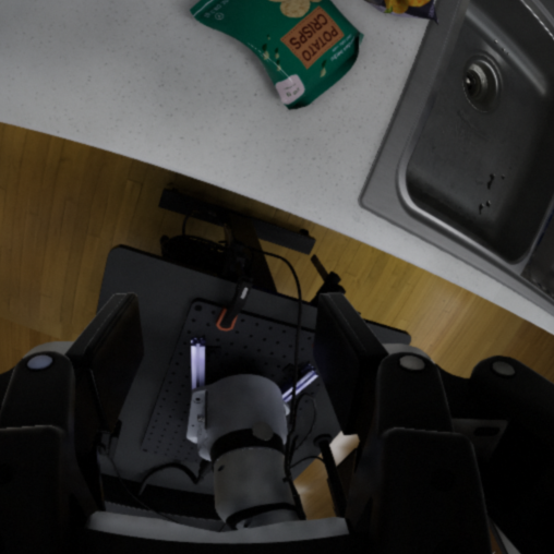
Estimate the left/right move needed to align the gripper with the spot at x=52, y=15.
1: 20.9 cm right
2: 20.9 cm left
2

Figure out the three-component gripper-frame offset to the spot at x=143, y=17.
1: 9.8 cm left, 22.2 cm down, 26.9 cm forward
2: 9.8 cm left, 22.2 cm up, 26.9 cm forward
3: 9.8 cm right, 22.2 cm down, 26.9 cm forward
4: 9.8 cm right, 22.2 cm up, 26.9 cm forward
2

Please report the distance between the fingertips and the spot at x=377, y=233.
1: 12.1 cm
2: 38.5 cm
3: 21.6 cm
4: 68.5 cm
2

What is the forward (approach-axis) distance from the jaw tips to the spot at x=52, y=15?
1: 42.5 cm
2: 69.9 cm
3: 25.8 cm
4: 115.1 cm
3

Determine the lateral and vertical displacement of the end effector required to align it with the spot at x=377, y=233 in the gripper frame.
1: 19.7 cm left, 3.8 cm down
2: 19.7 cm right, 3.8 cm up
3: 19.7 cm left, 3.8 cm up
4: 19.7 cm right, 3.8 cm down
4

